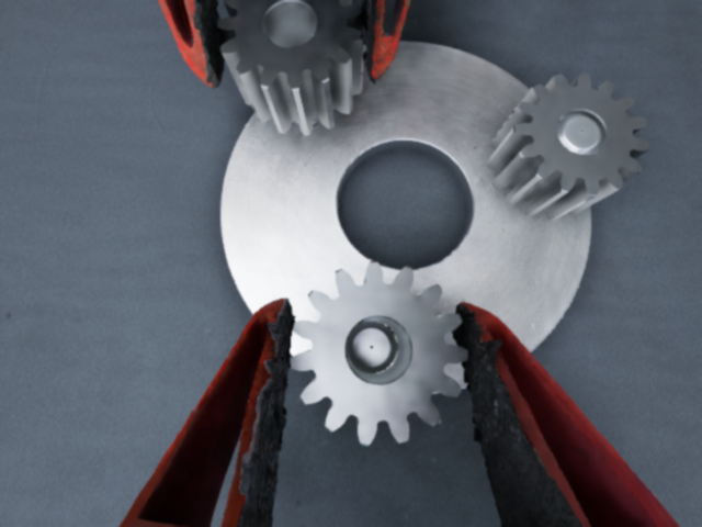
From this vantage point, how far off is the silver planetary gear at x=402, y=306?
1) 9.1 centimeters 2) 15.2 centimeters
1)

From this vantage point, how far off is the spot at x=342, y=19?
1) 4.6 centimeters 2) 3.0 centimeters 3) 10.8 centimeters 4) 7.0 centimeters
3)

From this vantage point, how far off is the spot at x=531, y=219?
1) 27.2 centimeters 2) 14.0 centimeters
2)

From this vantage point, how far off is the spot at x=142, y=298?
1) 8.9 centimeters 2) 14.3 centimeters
2)

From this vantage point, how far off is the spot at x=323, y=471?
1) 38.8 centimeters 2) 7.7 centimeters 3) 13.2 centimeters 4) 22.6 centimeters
3)

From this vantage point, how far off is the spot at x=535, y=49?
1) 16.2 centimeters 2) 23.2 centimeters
1)

